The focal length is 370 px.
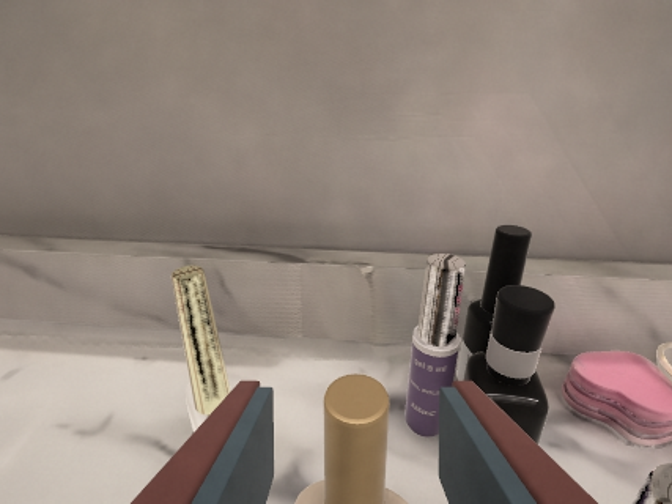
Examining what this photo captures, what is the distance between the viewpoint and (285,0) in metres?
0.18

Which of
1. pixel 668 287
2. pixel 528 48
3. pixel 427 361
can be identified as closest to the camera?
pixel 427 361

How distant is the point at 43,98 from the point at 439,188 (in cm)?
23.1

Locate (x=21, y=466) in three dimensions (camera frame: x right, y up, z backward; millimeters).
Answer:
(-136, -93, -163)

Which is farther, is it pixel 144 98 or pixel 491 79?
pixel 144 98

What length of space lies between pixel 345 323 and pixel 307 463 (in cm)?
8.7

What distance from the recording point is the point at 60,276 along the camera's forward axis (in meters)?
0.24

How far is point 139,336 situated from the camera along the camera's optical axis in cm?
24.4

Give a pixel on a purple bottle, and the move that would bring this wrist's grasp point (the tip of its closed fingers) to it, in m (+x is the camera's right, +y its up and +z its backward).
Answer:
(435, 364), offset (0.037, -0.010, -0.076)

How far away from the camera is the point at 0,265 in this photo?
0.24m

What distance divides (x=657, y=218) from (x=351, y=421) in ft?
0.72

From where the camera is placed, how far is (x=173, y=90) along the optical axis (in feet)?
0.67

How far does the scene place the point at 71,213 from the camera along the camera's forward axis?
0.799 feet

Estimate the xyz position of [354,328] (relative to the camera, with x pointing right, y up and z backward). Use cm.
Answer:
(1.2, -4.8, -23.2)

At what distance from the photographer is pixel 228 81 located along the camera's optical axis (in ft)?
0.65

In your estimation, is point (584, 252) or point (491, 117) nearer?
point (491, 117)

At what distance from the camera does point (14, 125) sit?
8.76 inches

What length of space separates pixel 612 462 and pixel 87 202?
317 millimetres
